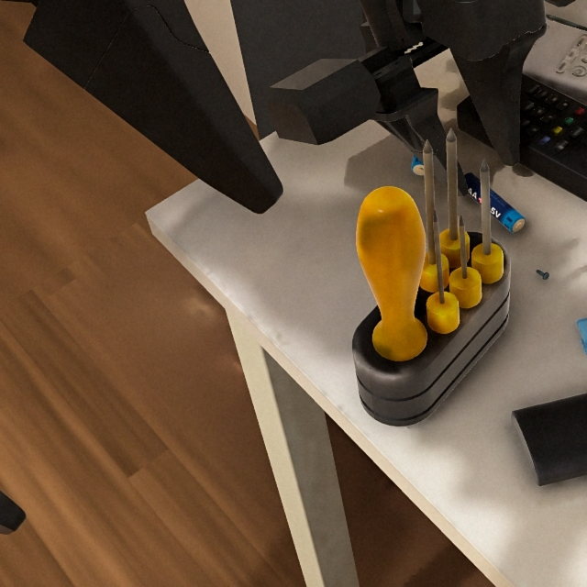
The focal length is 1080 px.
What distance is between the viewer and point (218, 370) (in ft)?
4.80

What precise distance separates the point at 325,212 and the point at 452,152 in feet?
0.52

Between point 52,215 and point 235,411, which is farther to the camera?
point 52,215

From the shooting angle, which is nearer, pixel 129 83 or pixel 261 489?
pixel 129 83

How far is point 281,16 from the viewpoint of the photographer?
960mm

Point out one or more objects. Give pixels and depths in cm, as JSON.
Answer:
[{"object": "large yellow screwdriver", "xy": [402, 242], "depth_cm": 43.1}, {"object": "small yellow screwdriver", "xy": [448, 305], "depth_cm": 49.6}, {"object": "blue battery", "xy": [506, 215], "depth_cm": 59.1}]

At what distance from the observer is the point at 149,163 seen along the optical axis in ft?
5.73

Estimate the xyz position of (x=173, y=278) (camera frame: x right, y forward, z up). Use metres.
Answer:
(-0.176, 1.581, 0.022)

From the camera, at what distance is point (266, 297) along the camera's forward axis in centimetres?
59.0

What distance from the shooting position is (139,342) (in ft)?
4.96

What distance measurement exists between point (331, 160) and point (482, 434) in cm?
21.0

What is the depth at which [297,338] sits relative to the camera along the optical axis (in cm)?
57.0

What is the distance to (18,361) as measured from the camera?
1.52 meters

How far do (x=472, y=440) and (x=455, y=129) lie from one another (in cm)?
21.7

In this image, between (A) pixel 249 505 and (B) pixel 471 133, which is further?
(A) pixel 249 505

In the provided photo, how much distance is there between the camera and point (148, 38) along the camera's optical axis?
22.7cm

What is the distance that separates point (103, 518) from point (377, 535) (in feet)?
1.12

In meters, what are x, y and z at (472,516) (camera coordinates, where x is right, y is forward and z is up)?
(0.082, 0.494, -0.102)
